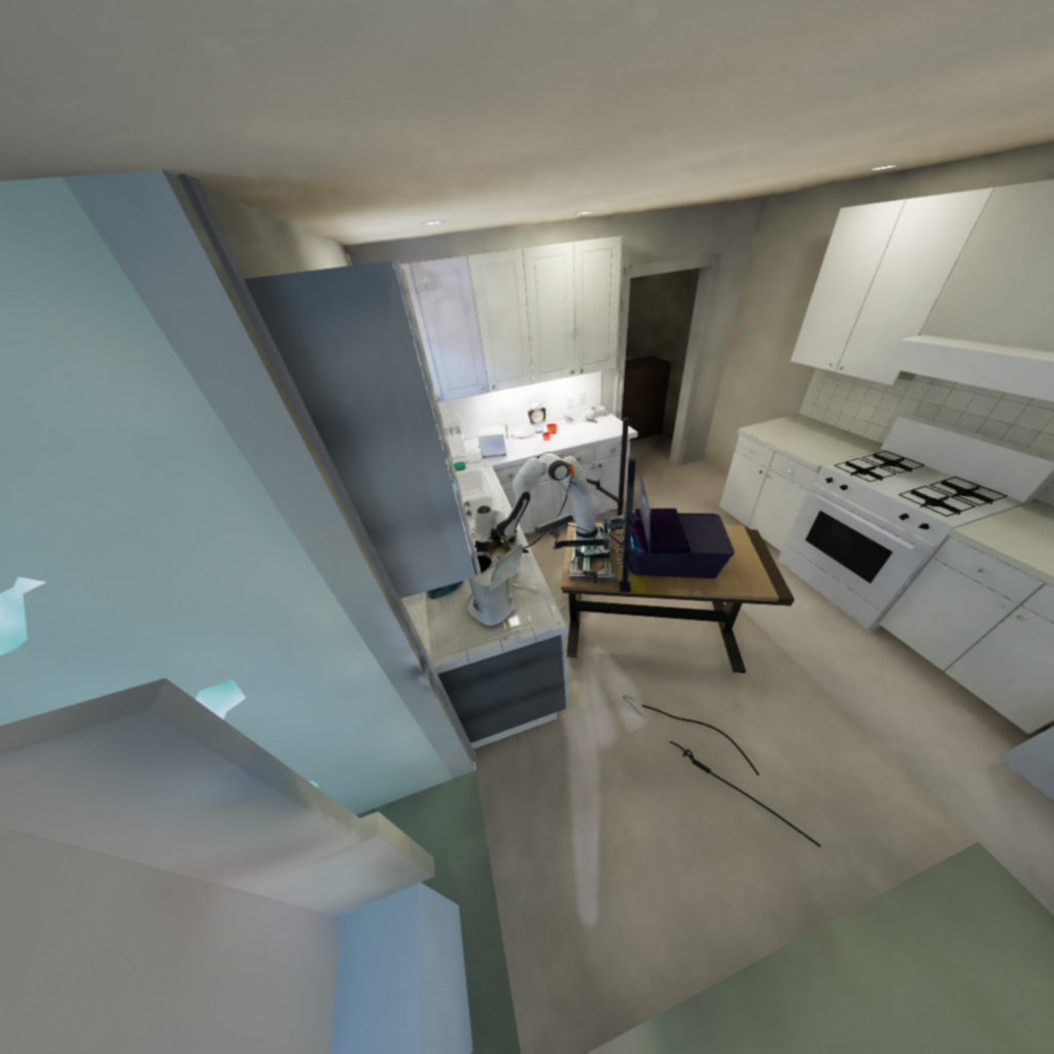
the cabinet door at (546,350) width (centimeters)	38
